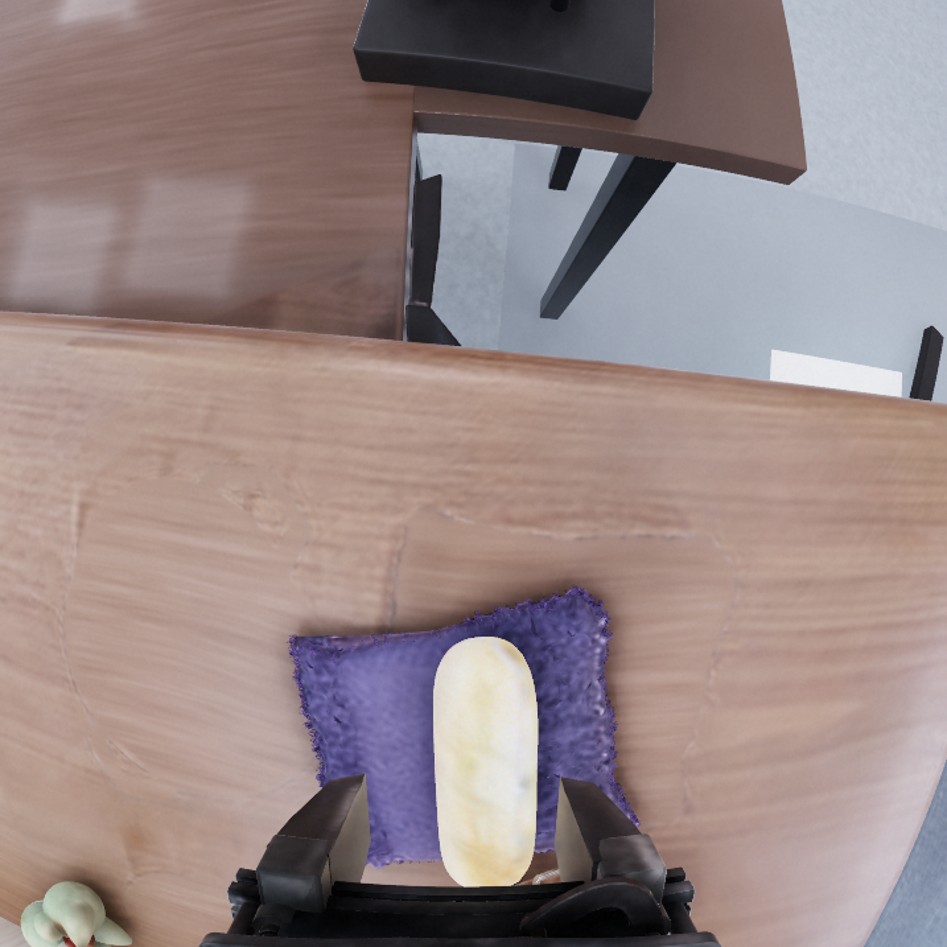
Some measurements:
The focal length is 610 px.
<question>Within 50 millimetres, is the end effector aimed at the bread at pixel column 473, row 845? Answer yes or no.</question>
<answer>yes</answer>
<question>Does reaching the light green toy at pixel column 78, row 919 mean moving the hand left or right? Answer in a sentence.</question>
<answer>Relative to my fingers, the light green toy at pixel column 78, row 919 is on my left.</answer>
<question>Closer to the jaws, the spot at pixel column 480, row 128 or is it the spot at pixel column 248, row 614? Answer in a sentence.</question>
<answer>Out of the spot at pixel column 480, row 128 and the spot at pixel column 248, row 614, the TCP is closer to the spot at pixel column 248, row 614.</answer>
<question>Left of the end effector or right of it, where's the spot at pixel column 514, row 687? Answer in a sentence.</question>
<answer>To reach the spot at pixel column 514, row 687, the hand has to go right.</answer>
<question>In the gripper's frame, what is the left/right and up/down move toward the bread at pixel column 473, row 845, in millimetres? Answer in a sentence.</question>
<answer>Aligning the claw with the bread at pixel column 473, row 845 in the tool frame takes 4 millimetres to the right and 31 millimetres down.</answer>
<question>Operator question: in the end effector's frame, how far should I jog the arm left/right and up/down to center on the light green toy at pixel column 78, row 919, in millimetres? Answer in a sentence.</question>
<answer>To line the gripper up with the light green toy at pixel column 78, row 919 in its own frame, it should move 174 millimetres to the left and 123 millimetres down.</answer>
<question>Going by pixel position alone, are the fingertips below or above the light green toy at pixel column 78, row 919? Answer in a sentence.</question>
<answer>The fingertips appear above the light green toy at pixel column 78, row 919 in the 2D image.</answer>
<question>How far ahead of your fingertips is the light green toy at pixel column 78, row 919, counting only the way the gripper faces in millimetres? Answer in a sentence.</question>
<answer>The remaining forward travel before the fingers are even with the light green toy at pixel column 78, row 919 is 40 millimetres.</answer>
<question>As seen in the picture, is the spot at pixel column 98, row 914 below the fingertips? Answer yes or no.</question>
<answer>Yes.</answer>
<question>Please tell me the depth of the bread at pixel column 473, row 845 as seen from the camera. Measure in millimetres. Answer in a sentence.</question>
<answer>Seen from the camera, the bread at pixel column 473, row 845 lies at a depth of 159 millimetres.</answer>
